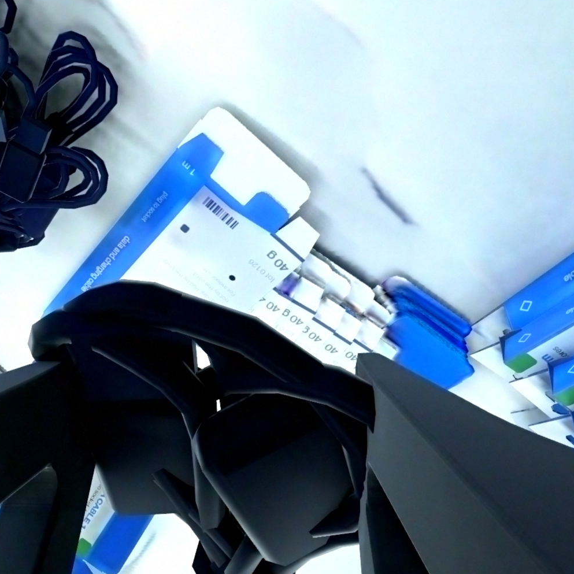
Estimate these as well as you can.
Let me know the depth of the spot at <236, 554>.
Somewhere near 0.091 meters.
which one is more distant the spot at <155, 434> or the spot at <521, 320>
The spot at <521, 320> is further away.
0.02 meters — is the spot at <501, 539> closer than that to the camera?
no
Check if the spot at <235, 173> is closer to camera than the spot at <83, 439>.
no
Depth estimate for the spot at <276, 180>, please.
I'd say 0.315 meters.
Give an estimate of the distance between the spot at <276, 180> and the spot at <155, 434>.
It comes to 0.246 meters.
